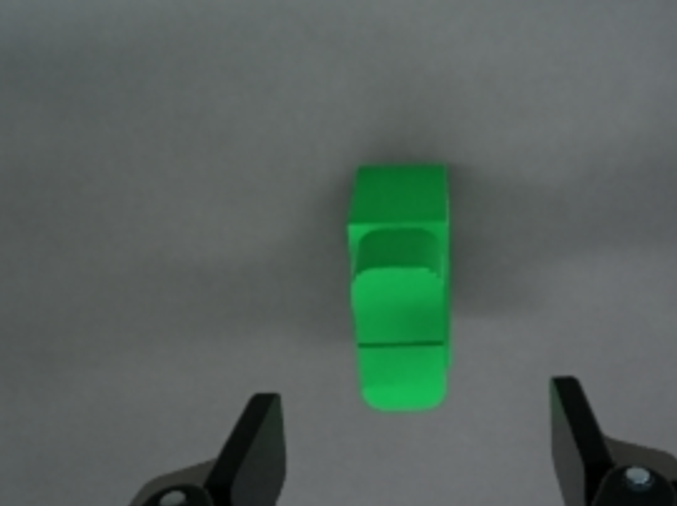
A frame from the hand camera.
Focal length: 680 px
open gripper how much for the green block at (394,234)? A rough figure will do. Approximately 3 cm.
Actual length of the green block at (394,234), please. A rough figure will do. Around 8 cm long.
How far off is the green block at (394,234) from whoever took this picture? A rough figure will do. About 21 cm.
